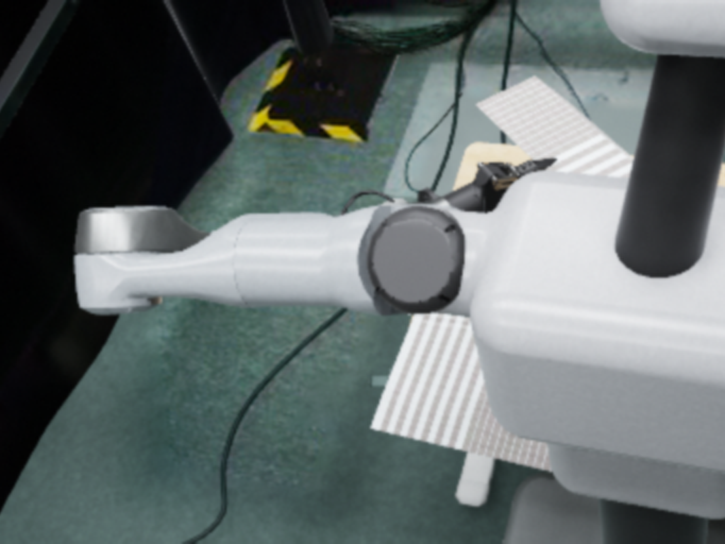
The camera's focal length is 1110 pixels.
(1) Can you tell me which is farther away, the surface at (34,267) or the surface at (321,34)?
Solution: The surface at (321,34) is the more distant one.
(2) which one closer to camera, the surface at (712,429) or the surface at (104,323)?
Solution: The surface at (712,429), it seems.
(3) How far does the camera sit from the surface at (87,63)? No need to be exact.
Solution: I'd estimate 2.6 m.
(4) Now find how far the surface at (201,8) is from the surface at (104,323). No need to be exact.
Solution: approx 0.9 m
(5) Tell me how far into the scene the surface at (201,8) sits, measured from the camera. No need to be exact.
Solution: 3.0 m or so.
(6) Where along the depth axis is the surface at (110,146), counting from the camera? No need to be exact.
Solution: Roughly 2.7 m.
(7) If you measured straight from the surface at (87,63) to the surface at (110,146) with a ruler, what would you get? No need to be exact.
Solution: Close to 0.2 m.
